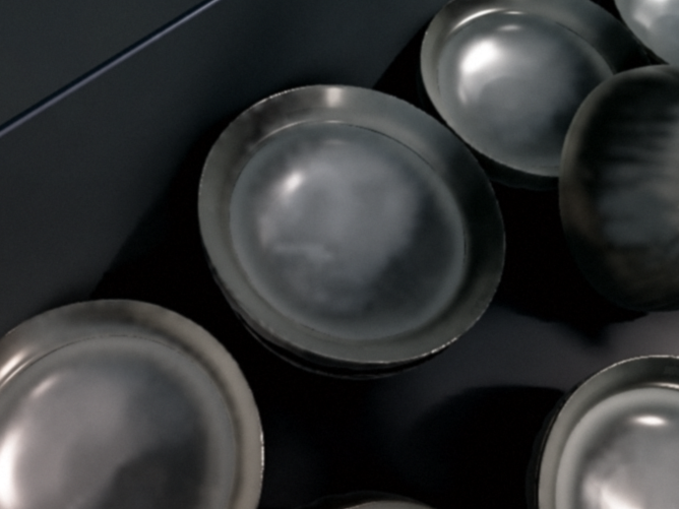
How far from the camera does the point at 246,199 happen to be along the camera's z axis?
0.217 meters

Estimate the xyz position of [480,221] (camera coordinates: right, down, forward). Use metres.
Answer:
(0.056, -0.013, 0.222)

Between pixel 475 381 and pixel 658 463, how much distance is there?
79 mm

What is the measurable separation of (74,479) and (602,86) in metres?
0.275

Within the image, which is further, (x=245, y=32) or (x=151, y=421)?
(x=151, y=421)

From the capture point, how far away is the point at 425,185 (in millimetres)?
238

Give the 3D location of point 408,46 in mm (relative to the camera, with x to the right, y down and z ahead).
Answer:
(35, -105, 278)

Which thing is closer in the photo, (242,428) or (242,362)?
(242,428)

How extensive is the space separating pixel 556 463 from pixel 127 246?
0.184 meters

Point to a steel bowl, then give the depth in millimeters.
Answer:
[384,223], 238 millimeters

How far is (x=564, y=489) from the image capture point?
0.217 m

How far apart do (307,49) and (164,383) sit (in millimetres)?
144

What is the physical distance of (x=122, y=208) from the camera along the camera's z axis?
0.651 ft

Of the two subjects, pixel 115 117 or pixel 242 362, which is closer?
pixel 115 117

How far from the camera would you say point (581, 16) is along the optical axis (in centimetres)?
29.0

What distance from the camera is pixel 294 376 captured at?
25.3 cm

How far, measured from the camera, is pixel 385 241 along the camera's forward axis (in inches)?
9.25

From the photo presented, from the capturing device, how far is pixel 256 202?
0.221 meters
